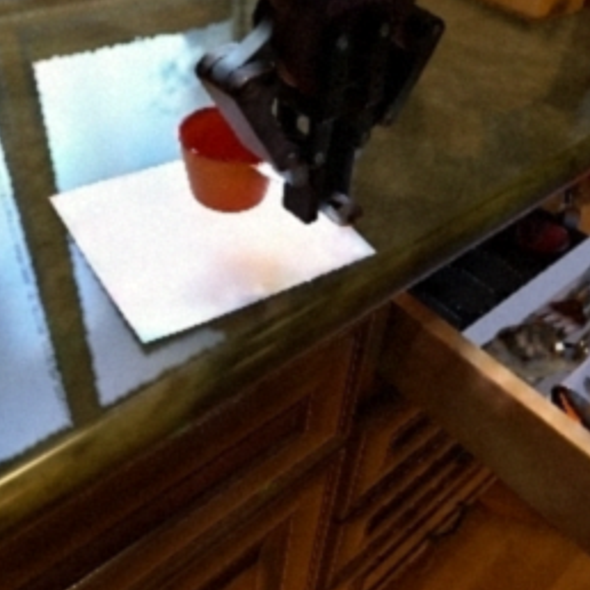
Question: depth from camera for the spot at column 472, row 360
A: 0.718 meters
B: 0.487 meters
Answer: B

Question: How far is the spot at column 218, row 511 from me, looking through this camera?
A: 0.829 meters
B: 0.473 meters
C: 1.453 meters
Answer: B

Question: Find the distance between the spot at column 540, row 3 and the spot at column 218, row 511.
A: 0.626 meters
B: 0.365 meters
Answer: A

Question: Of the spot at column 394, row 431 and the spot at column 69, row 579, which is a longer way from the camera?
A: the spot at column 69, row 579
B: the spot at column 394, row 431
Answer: B

